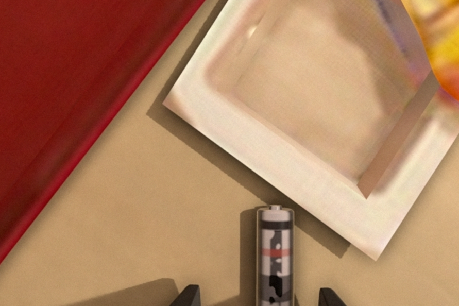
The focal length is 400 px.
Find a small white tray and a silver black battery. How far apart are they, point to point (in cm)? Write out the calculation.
Small white tray: pixel (407, 55), depth ≈ 11.6 cm
Silver black battery: pixel (277, 223), depth ≈ 10.7 cm
Offset across the image ≈ 6.0 cm
Depth offset = 11.6 − 10.7 = 0.9 cm
Total distance = √(offset across the image² + depth offset²) = √(6.0² + 0.9²) = 6.1 cm
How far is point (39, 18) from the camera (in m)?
0.083
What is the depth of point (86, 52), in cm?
10.1
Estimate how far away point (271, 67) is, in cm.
11.8
